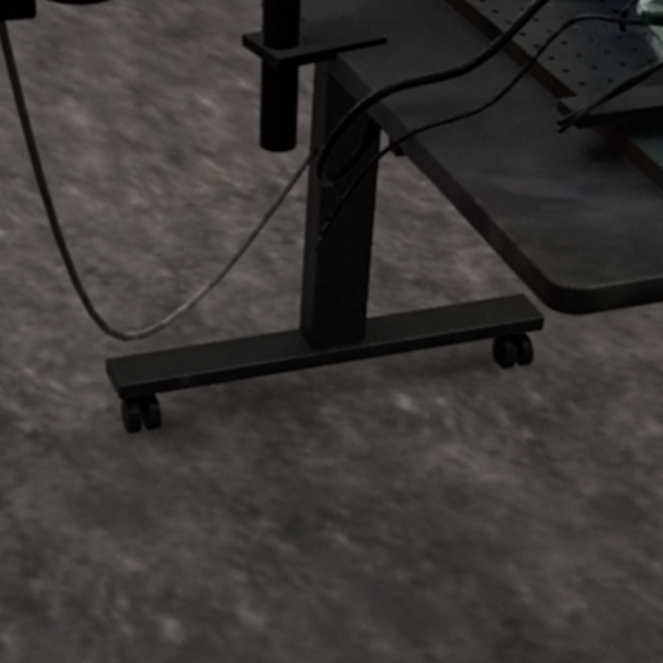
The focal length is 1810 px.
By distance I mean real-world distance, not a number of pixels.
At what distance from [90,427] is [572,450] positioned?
0.64 m

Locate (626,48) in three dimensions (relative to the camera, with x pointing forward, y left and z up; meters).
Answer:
(1.471, -0.239, 0.230)

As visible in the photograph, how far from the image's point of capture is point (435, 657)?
2056 mm

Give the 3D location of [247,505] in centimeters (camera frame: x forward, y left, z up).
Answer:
(228.2, 10.6, -21.9)

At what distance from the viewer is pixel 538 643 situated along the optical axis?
6.839 feet

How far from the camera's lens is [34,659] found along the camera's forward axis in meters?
2.02

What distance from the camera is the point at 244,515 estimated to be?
89.14 inches

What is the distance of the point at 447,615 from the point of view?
2118mm

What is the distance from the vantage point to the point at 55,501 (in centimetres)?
227.3

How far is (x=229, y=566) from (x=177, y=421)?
31.5 centimetres

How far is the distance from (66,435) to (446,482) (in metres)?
0.51

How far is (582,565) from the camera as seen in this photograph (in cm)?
221.0

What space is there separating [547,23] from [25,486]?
3.521ft

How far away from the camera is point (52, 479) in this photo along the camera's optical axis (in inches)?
91.01

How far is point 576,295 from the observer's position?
117.3cm

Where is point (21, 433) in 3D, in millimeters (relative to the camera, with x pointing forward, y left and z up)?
(2396, 411, -134)
